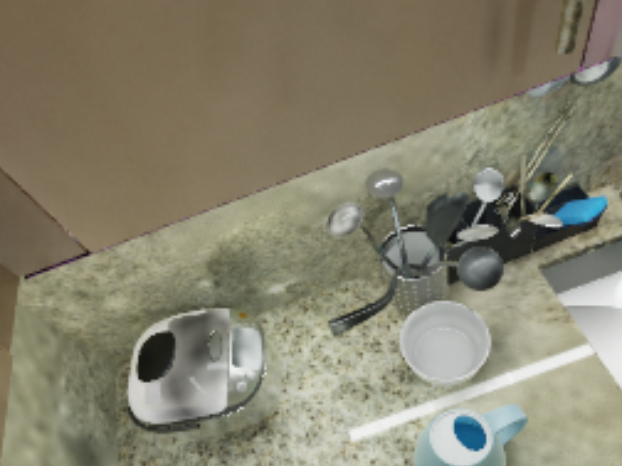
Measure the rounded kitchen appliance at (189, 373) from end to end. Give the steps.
Real span ≈ 24.8 cm
Edge pixels: (131, 373), (280, 373)
Apparent span = 280 - 131 = 149 px
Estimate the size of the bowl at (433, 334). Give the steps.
Real span ≈ 15.4 cm
Edge pixels: (414, 313), (476, 374)
Apparent span = √((476 - 414)² + (374 - 313)²) = 87 px
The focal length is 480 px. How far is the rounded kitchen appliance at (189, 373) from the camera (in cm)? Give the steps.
Depth = focal length · real span / apparent span = 480 · 24.8 / 149 = 79.9 cm
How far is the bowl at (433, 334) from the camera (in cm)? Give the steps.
Depth = focal length · real span / apparent span = 480 · 15.4 / 87 = 85.0 cm
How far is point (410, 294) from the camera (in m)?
0.885
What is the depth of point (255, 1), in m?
0.280
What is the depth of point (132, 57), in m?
0.285
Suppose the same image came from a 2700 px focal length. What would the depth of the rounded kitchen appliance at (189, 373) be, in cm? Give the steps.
Depth = focal length · real span / apparent span = 2700 · 24.8 / 149 = 449.4 cm
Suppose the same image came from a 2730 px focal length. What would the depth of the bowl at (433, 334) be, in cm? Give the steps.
Depth = focal length · real span / apparent span = 2730 · 15.4 / 87 = 483.2 cm
